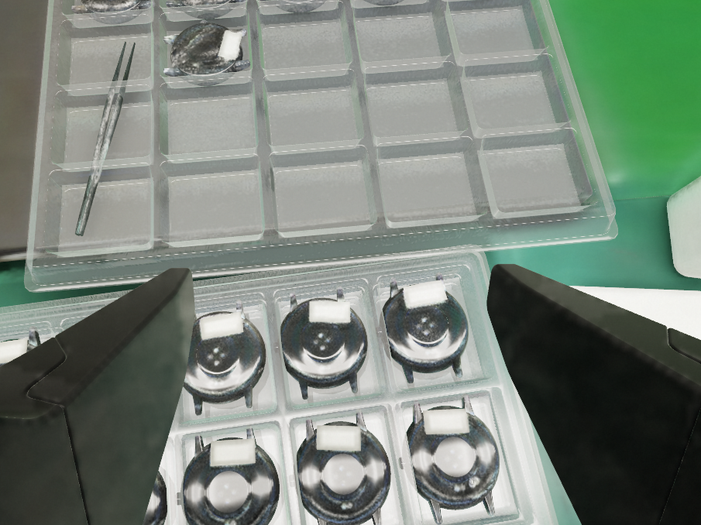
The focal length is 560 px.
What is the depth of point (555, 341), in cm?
8.7
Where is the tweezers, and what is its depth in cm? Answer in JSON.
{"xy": [99, 155], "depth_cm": 32.5}
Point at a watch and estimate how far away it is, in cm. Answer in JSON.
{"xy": [353, 458], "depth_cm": 25.7}
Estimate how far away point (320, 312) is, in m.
0.281
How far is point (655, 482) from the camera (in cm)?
6.8
